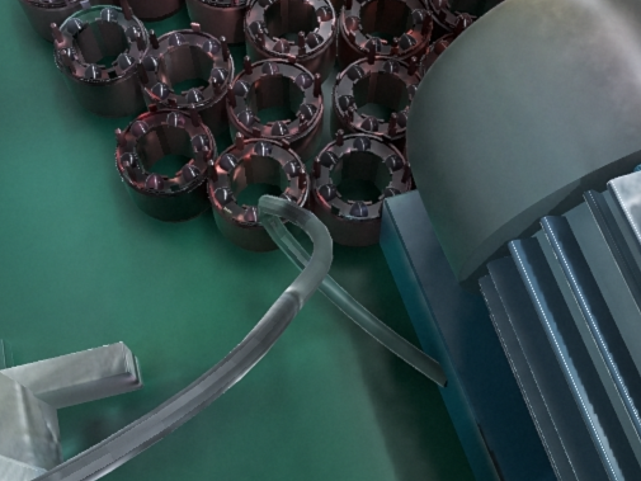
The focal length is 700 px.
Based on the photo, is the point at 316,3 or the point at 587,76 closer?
the point at 587,76

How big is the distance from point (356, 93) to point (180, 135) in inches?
3.63

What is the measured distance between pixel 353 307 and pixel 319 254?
0.077 metres

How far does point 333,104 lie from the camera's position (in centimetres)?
36.3

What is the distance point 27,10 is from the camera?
1.280ft

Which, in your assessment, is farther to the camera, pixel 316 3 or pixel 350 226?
pixel 316 3

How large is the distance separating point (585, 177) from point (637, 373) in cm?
5.6

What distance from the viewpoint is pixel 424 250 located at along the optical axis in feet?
1.000

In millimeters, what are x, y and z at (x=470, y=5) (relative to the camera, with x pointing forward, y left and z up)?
(416, -84, 130)

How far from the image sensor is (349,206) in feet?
1.112

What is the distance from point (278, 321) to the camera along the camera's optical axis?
0.667 ft

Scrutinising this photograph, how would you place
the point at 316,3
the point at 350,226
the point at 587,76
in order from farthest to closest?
the point at 316,3 > the point at 350,226 > the point at 587,76

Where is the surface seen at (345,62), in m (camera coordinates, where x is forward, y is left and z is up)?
(0.392, -0.014, 0.093)

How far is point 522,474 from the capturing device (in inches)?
10.45

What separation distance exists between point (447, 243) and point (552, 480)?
105 millimetres

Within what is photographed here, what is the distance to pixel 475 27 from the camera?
22.8 centimetres

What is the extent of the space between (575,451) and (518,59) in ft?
0.382

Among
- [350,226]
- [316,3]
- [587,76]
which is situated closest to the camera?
[587,76]

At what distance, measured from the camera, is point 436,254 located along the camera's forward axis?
0.998ft

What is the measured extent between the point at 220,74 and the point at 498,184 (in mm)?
194

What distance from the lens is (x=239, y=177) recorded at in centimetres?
35.7

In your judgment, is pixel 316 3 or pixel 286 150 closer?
pixel 286 150

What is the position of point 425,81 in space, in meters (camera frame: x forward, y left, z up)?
(0.242, -0.035, 0.052)
